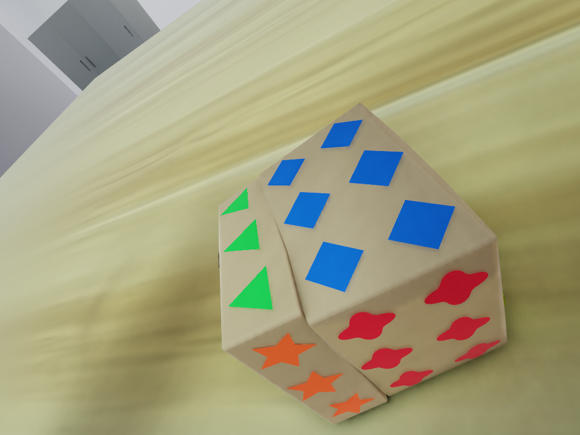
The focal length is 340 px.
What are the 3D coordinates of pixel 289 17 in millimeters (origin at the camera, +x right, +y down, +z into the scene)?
(0, -237, 397)

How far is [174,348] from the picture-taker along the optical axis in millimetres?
156

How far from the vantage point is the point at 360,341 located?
7.1 centimetres

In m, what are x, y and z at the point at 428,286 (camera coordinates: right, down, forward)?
(0.025, 0.012, 0.061)

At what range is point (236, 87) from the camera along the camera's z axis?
0.339 m

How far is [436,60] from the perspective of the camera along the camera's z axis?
7.53 inches

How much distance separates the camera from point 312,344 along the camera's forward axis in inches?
2.72

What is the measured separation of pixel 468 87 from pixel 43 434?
26.9cm

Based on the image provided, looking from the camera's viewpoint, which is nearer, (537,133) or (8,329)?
(537,133)

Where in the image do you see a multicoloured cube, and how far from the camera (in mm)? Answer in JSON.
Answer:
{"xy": [335, 249], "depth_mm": 69}

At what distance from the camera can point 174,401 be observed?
137 millimetres

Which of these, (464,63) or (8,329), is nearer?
(464,63)

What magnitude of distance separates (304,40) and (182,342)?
28.9 cm

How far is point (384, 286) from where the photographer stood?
0.197 feet

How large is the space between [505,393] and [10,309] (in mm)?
354

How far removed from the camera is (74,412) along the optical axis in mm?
164

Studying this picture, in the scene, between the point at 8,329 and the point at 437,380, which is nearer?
the point at 437,380

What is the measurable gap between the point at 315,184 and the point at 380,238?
0.025 meters
